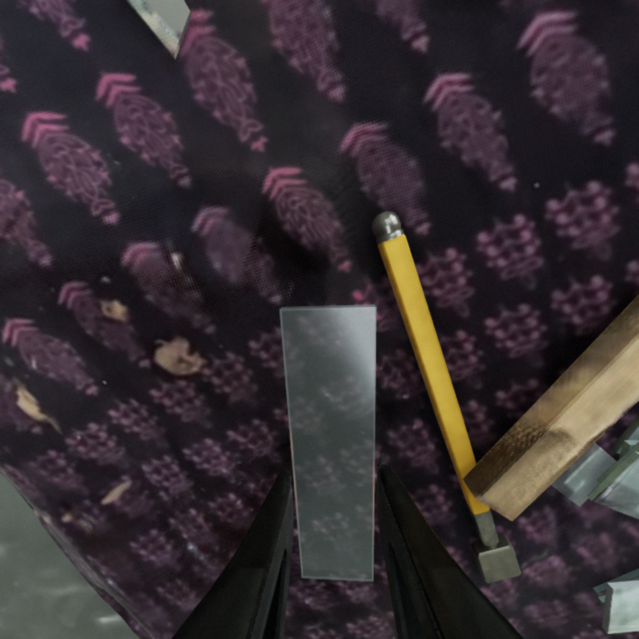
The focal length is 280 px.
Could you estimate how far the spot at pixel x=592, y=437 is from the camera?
0.102 m

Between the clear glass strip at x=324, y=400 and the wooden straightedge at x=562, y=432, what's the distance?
0.089 m

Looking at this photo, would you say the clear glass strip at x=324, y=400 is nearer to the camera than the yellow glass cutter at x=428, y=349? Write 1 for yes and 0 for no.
1

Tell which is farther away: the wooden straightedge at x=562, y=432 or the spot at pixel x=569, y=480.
the spot at pixel x=569, y=480

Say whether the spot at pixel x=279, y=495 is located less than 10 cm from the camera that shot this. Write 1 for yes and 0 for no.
1

